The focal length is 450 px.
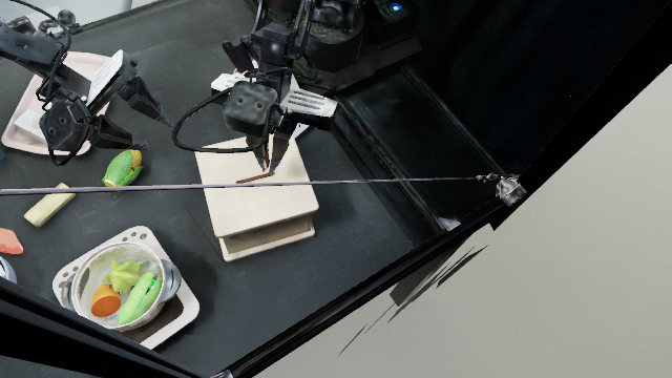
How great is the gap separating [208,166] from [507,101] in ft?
1.587

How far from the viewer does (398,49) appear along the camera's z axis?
35.61 inches

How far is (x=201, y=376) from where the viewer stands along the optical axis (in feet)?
1.813

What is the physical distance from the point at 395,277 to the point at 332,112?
0.324 metres

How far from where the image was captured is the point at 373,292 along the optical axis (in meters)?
0.717

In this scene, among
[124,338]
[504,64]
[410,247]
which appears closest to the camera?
[124,338]

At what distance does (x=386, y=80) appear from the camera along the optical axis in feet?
3.017

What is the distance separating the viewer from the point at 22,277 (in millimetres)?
680

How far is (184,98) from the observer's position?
0.855 m

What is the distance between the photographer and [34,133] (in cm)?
76.6

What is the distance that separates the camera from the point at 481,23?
0.706m

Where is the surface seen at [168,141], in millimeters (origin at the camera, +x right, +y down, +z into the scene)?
(-301, -86, 809)

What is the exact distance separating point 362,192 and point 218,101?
0.331 metres

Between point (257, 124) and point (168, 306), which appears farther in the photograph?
point (168, 306)

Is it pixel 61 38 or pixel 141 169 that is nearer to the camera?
pixel 141 169

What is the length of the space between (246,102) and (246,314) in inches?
14.24

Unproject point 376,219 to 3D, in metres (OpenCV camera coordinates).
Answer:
(0.069, 0.053, 0.773)
